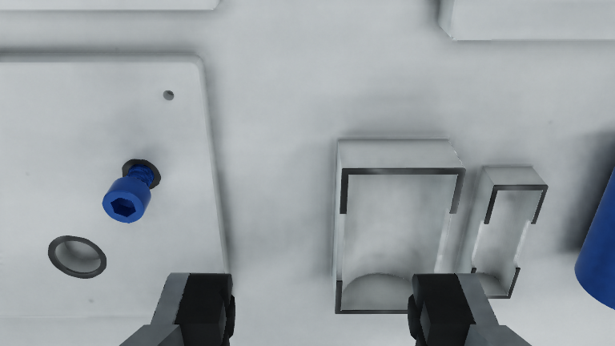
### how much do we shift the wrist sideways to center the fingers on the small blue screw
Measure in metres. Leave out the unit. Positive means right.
-0.06

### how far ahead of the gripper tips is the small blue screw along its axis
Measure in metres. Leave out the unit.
0.03

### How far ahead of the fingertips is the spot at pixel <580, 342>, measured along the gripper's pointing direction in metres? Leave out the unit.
0.06

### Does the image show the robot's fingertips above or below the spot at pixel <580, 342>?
Above

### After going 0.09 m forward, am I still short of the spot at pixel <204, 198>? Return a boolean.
False

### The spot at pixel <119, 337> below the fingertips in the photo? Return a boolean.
True

